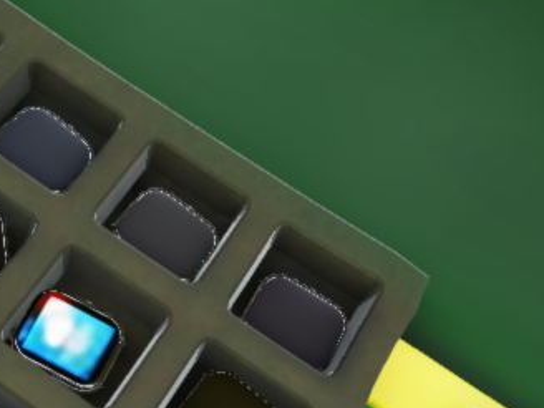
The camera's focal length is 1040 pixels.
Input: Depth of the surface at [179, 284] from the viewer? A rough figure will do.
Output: 20 inches.
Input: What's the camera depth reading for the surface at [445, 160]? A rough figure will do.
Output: 25 inches.
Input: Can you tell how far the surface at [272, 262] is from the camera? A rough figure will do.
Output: 22 inches.
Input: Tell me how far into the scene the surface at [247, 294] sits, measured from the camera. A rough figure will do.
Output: 21 inches.
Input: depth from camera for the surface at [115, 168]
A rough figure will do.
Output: 21 inches.
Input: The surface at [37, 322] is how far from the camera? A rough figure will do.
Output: 19 inches.
